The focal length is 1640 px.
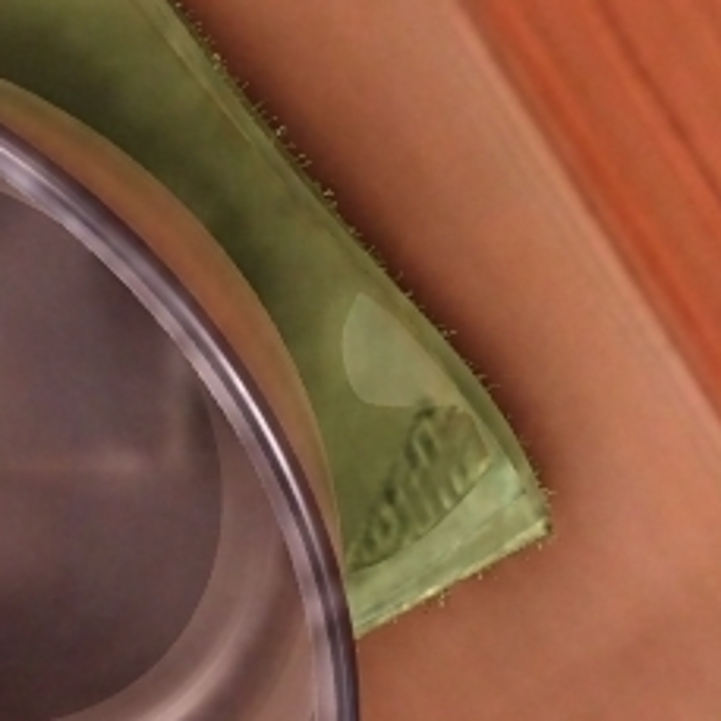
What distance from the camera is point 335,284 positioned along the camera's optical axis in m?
0.175

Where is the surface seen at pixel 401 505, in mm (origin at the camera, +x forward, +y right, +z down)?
(180, 5, 16)

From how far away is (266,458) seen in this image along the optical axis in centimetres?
12.9

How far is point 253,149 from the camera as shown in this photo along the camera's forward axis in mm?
171

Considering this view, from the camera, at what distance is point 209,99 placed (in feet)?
0.558

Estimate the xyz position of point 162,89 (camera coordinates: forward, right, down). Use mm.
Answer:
(170, -20, -28)

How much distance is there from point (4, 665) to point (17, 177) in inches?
3.56

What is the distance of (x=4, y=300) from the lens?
0.182 meters

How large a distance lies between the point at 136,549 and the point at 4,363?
1.03 inches

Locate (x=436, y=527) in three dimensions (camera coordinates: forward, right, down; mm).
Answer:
(182, 8, 19)

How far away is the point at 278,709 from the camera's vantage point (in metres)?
0.181

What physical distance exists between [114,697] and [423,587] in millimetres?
41

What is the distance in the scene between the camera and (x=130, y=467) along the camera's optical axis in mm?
186

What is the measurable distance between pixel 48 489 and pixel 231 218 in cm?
4.0

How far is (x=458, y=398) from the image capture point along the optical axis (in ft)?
0.576

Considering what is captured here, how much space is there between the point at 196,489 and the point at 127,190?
5.2 centimetres

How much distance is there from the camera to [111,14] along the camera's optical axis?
16.9cm
